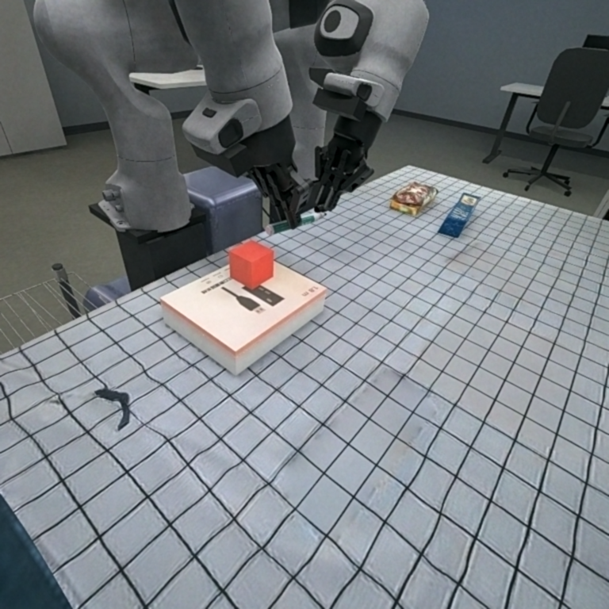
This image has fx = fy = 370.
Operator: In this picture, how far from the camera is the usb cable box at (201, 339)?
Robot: 51.0 cm
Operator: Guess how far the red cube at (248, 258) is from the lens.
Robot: 54.7 cm
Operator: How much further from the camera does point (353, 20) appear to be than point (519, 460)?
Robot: 14.5 cm
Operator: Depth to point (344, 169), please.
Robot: 64.6 cm
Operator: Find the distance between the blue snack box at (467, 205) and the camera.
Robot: 93.6 cm
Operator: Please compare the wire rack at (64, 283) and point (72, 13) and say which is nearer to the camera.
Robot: point (72, 13)
